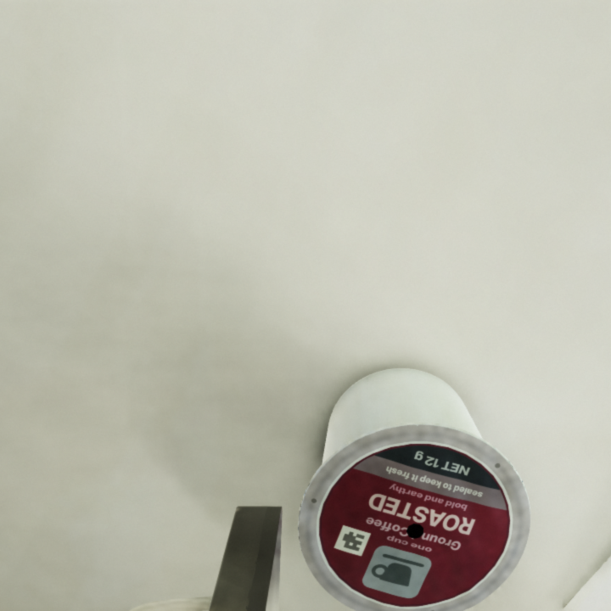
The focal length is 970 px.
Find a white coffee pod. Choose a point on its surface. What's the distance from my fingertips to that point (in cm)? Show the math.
Where the fingertips would meet: pixel (504, 544), depth ≈ 16.7 cm
White coffee pod: pixel (439, 534), depth ≈ 21.1 cm
Forward = object depth - fingertip depth = 21.1 - 16.7 = 4.4 cm
Right of the fingertips ≈ -0.7 cm
Down from the fingertips ≈ 0.9 cm
Straight-line distance = √(forward² + right² + down²) = √(4.4² + (-0.7)² + 0.9²) = 4.5 cm
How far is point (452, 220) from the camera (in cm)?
23.3
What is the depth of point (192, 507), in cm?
26.0
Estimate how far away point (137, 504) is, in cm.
25.9
